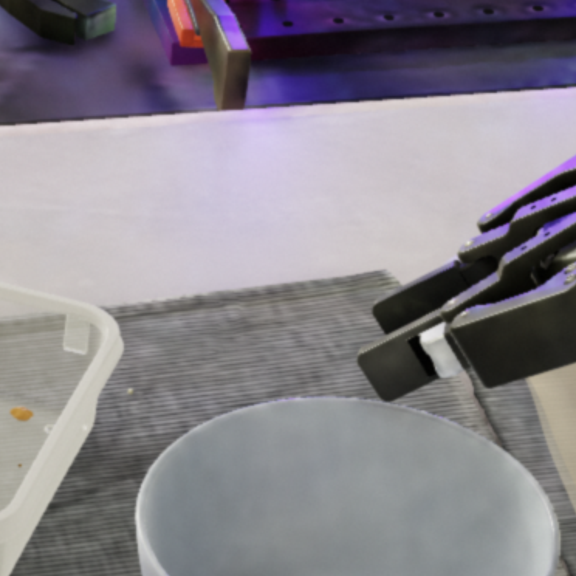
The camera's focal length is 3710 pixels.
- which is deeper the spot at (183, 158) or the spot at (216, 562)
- Farther: the spot at (183, 158)
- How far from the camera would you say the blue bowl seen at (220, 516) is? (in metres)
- About 1.36 metres from the camera.
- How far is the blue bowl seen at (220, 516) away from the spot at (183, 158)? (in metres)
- 0.31 metres
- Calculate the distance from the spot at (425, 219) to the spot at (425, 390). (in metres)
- It's about 0.13 metres.
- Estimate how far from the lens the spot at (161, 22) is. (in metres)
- About 1.75 metres from the camera.
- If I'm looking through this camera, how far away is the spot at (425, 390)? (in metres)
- Roughly 1.50 metres.
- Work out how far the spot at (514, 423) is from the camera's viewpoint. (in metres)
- Its depth is about 1.49 metres.
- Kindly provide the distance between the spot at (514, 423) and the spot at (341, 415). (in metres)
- My estimate is 0.14 metres.
